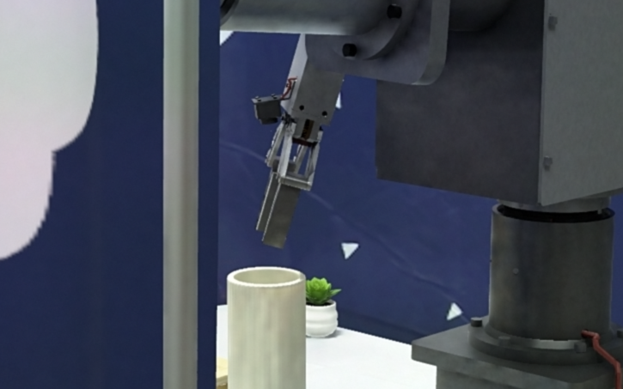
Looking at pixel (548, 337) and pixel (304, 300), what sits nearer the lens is pixel (548, 337).
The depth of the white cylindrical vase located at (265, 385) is 1.71 meters.
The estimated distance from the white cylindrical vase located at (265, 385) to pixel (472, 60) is 0.50 meters.
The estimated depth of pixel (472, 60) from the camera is 1.34 meters.
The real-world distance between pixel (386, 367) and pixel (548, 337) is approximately 0.71 meters.
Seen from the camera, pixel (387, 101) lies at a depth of 1.40 meters.
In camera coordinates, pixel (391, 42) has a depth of 1.25 meters.
